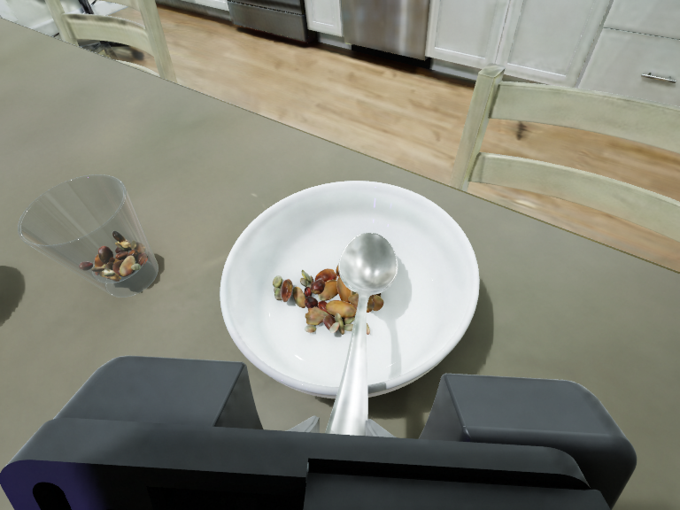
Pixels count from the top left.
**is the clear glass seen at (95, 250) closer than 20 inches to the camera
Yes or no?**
yes

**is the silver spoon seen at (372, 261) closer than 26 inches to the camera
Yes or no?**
yes

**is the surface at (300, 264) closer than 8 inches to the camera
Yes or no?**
no

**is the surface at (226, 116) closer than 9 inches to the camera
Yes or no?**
no

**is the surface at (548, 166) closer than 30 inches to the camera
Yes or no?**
yes

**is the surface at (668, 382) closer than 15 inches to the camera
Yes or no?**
yes

